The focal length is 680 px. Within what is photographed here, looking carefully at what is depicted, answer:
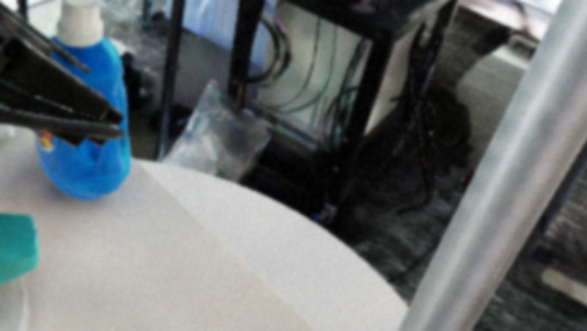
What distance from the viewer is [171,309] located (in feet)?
1.254

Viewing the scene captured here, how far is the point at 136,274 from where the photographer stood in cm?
39.7

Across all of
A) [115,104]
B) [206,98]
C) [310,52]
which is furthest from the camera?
[206,98]

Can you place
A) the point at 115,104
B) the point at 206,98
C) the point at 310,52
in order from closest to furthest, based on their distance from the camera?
1. the point at 115,104
2. the point at 310,52
3. the point at 206,98

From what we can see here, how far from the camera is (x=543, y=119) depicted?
20.0 cm

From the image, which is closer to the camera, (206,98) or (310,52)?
(310,52)

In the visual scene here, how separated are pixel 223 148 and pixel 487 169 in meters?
1.950

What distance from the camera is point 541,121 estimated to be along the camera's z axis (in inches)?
7.88

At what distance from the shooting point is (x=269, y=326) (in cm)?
38.6

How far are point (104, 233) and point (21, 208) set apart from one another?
0.178 ft

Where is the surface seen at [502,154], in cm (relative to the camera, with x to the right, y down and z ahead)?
(6.5, -0.3, 21.3)

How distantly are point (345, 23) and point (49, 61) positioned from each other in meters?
1.526

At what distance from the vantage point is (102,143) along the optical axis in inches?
14.80

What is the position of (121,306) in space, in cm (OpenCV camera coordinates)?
(-9.6, 7.8, 37.8)

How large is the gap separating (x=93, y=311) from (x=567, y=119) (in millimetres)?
273

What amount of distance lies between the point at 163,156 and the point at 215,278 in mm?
1884

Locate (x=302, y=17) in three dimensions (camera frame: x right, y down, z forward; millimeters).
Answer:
(26, -421, 1950)

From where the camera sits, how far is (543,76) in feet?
0.643

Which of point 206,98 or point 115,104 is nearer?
point 115,104

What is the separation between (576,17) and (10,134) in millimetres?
389

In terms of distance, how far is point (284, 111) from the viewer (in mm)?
2151

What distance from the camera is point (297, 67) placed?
6.702 ft
